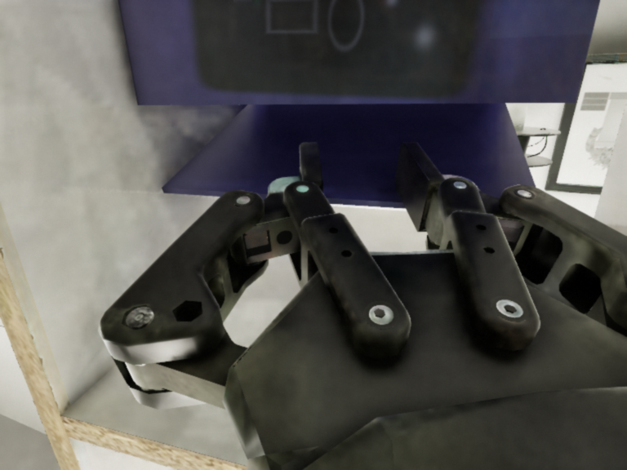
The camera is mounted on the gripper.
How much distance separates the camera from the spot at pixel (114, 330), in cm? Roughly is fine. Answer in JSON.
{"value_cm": 7}
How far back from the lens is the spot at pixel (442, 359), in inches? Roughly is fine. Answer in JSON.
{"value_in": 3}
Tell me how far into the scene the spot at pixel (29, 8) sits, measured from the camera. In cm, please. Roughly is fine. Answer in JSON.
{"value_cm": 12}
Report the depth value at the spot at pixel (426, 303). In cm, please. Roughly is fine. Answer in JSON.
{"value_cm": 8}
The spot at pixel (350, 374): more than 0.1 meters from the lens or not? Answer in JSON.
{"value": false}
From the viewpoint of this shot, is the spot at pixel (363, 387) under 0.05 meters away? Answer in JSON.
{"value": false}
